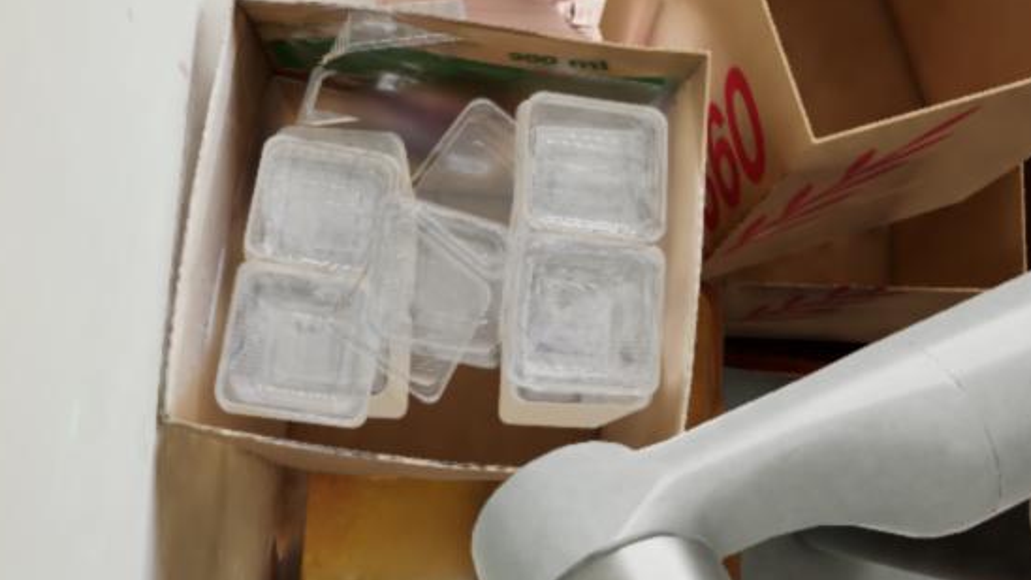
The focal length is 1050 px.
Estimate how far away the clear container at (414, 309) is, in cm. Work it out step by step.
Physical size ≈ 9.6 cm
Edge pixels: (429, 357), (452, 209)
Apparent size = √((452 − 429)² + (357 − 209)²) = 150 px
Depth = focal length × physical size / apparent size = 1050 × 9.6 / 150 = 67.2 cm
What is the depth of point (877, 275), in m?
1.424
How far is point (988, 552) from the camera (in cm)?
93.1
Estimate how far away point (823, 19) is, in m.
1.109
